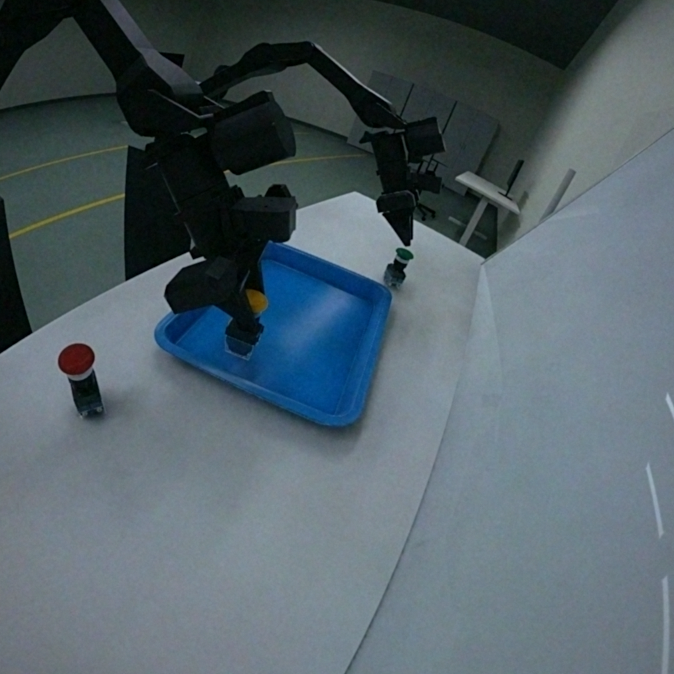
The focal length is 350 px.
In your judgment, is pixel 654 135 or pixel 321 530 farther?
pixel 654 135

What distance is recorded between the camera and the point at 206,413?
36.4 centimetres

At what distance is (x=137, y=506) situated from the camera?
26.0 centimetres

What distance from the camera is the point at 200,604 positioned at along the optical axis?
0.711 feet

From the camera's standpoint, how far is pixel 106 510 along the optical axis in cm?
24.4

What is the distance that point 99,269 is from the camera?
1.576 metres

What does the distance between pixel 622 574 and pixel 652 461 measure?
0.093m

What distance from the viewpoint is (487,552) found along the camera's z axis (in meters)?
0.241

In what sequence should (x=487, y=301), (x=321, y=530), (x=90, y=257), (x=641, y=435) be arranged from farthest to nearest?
(x=90, y=257), (x=487, y=301), (x=321, y=530), (x=641, y=435)

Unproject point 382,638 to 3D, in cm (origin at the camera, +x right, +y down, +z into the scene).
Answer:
(4.0, 26.3, 22.4)

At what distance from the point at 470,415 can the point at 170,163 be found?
0.459 m

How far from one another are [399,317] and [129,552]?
0.552 meters

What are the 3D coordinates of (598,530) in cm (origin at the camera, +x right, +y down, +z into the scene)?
(19.0, 14.0, 17.6)

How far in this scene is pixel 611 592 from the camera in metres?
0.130

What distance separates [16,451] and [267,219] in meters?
0.350

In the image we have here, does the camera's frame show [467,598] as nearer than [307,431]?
Yes

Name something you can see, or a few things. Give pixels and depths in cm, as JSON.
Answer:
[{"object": "green button", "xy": [390, 278], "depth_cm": 69.7}, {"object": "red button", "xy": [81, 371], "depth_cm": 25.8}]

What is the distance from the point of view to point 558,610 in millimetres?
148
